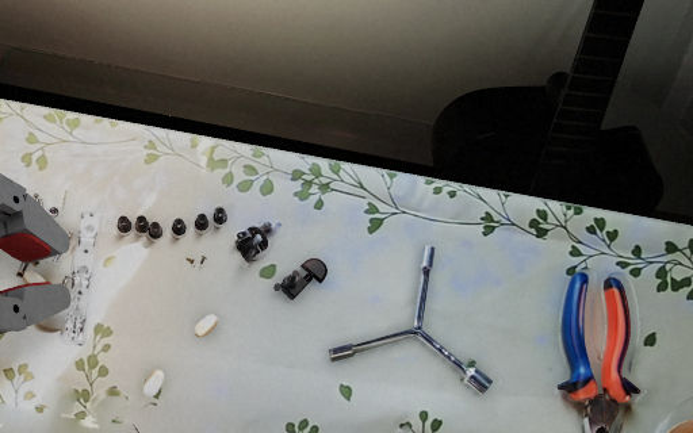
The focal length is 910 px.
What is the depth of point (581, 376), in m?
0.711
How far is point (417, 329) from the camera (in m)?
0.713
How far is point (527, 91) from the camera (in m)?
1.065
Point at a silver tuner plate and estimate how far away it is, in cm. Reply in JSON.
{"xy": [80, 253], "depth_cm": 69.9}
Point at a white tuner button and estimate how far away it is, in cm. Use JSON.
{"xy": [156, 384], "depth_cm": 66.9}
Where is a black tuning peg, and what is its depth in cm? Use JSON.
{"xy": [247, 246], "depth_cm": 71.0}
